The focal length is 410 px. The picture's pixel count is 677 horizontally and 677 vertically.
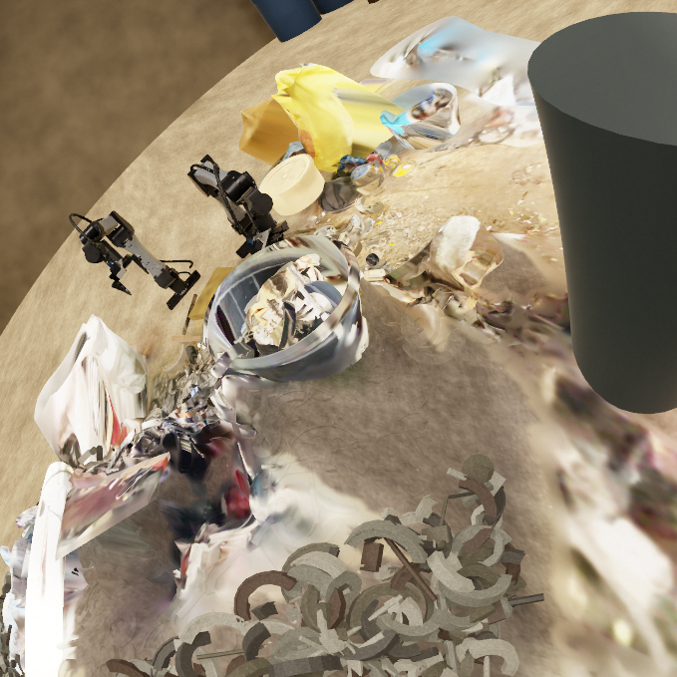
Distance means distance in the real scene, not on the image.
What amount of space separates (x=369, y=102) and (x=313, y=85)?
0.723 feet

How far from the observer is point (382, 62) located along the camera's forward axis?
170.7 centimetres

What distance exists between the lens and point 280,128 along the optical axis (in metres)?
1.636

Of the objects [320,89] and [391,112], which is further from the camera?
[391,112]

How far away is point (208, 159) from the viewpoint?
1.170 metres

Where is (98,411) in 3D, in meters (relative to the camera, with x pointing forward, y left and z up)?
(1.224, 0.814, -0.250)

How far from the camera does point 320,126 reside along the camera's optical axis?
1.458m

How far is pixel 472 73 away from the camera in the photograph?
136.4 cm

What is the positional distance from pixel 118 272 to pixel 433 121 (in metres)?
1.149

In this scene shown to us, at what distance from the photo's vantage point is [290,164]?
1.573 metres

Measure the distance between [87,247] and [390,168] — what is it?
1075 mm

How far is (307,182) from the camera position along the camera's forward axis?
146.9cm

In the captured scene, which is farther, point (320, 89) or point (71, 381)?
point (320, 89)

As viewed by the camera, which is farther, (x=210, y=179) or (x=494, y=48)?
(x=494, y=48)

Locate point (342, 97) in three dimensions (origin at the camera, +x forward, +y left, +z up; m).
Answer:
(1.305, -0.004, 0.863)

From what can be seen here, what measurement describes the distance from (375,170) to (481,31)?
0.846 meters

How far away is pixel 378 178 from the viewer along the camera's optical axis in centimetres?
134.8
